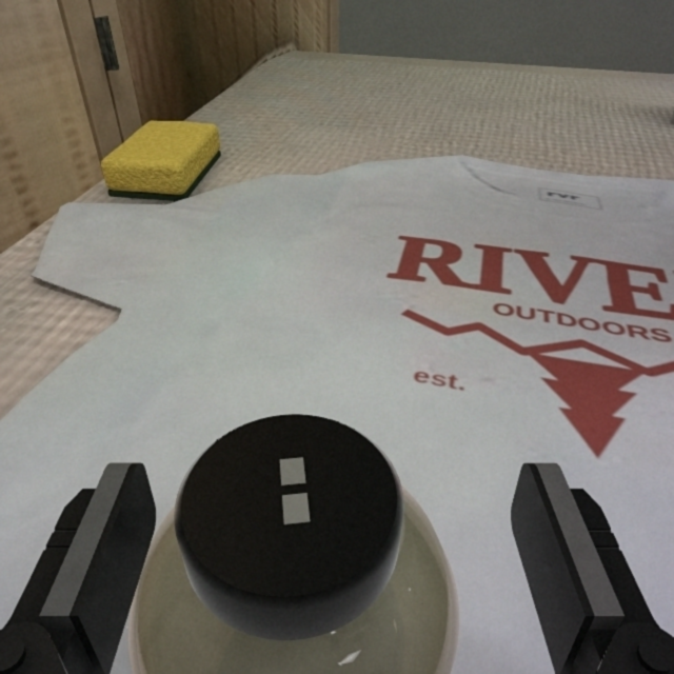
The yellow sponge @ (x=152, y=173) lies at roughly 17in from the camera.
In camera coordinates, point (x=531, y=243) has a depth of 15in.
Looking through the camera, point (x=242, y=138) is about 22in away.
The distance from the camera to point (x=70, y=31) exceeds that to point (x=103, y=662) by 16in.
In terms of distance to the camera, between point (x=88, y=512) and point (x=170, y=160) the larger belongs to point (x=170, y=160).
